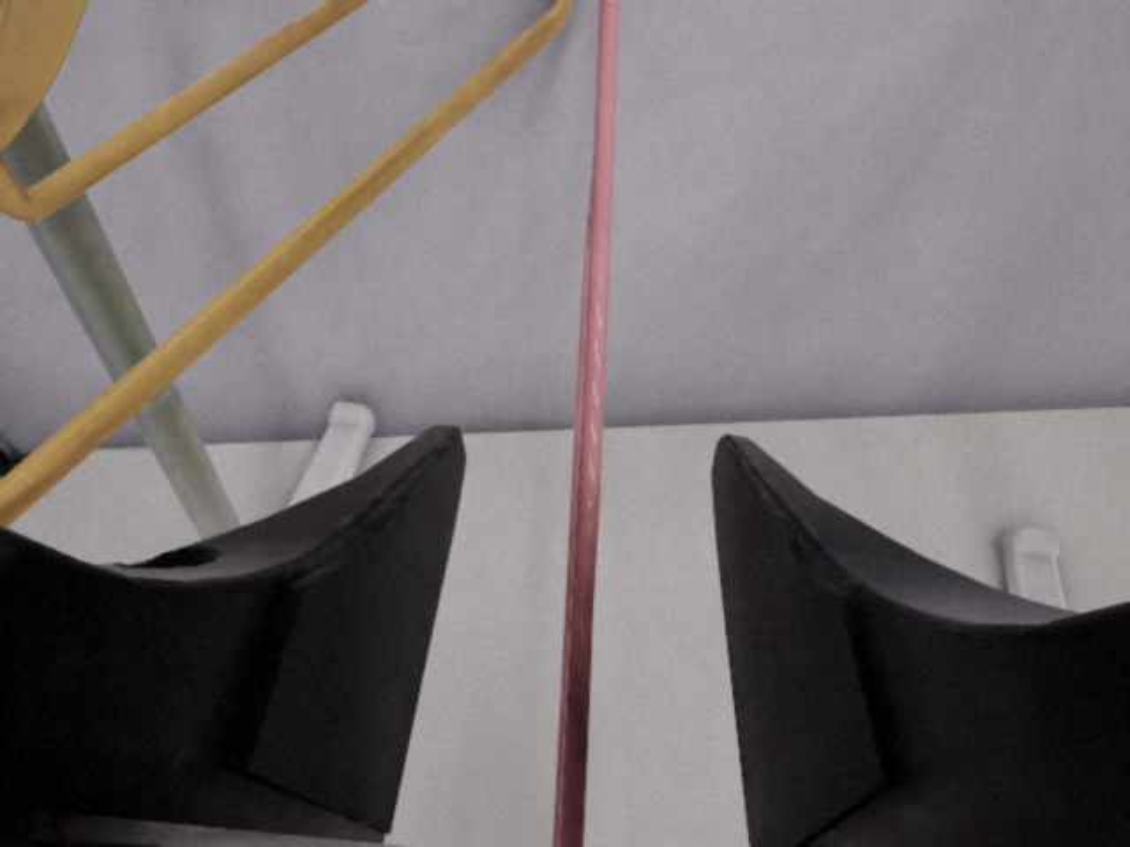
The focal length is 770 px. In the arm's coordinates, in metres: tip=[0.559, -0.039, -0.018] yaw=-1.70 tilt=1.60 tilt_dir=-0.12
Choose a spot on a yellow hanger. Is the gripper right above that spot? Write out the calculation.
Yellow hanger: at (59, 464)
Spot straight below the gripper: (583, 440)
Gap right in the picture ~ -0.147 m
Gap up in the picture ~ 0.027 m, after correcting for the viewing angle (in raw pixels, the point is below the landing spot)
Picture right, in the arm's axes = (cos(yaw), sin(yaw)) = (cos(-1.70), sin(-1.70)) = (-0.129, -0.992)
Picture up, in the arm's axes = (-sin(yaw), cos(yaw)) = (0.992, -0.129)
Move = gap right * picture right + gap up * picture up = -0.147 * (-0.129, -0.992) + 0.027 * (0.992, -0.129) = (0.046, 0.142) m
Goal = tip + move = (0.559, -0.039) + (0.046, 0.142) = (0.605, 0.103) m
Distance to move = sqrt(0.046**2 + 0.142**2) = 0.149 m
Lined up (within 0.02 m)? 0.149 >= 0.02, so no
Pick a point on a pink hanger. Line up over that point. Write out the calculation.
Pink hanger: at (601, 265)
Spot straight below the gripper: (583, 440)
Gap right in the picture ~ 0.002 m
Gap up in the picture ~ 0.031 m
Picture right, in the arm's axes = (cos(yaw), sin(yaw)) = (cos(-1.70), sin(-1.70)) = (-0.129, -0.992)
Picture up, in the arm's axes = (-sin(yaw), cos(yaw)) = (0.992, -0.129)
Move = gap right * picture right + gap up * picture up = 0.002 * (-0.129, -0.992) + 0.031 * (0.992, -0.129) = (0.030, -0.006) m
Goal = tip + move = (0.559, -0.039) + (0.030, -0.006) = (0.589, -0.045) m
Distance to move = sqrt(0.030**2 + (-0.006)**2) = 0.031 m
Lined up before moving (within 0.02 m)? 0.031 >= 0.02, so no
